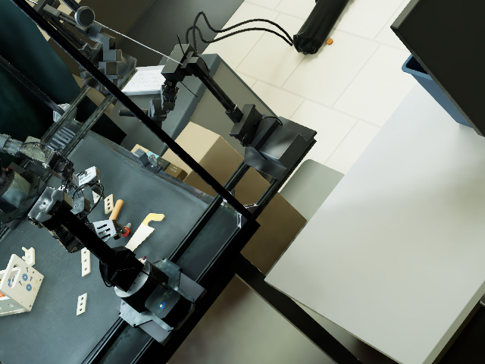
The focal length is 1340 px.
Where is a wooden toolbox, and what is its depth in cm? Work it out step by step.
Location: (21, 299)
Opposite edges: (21, 259), (21, 312)
Span in the image = 312 - 259 = 53 px
Real span ≈ 15.8 cm
Depth = focal length × real span / span in the image = 1340 × 15.8 / 53 = 399.5 cm
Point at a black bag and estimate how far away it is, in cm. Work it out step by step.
Location: (308, 37)
Opposite edges: (316, 3), (339, 17)
Span in the image = √((339 - 316)² + (17 - 3)²) = 27 px
Real span ≈ 10.6 cm
Depth = focal length × real span / span in the image = 1340 × 10.6 / 27 = 526.1 cm
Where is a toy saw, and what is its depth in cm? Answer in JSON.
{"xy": [145, 233], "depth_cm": 385.0}
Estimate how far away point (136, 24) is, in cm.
552.7
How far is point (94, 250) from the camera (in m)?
3.46
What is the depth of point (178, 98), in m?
4.67
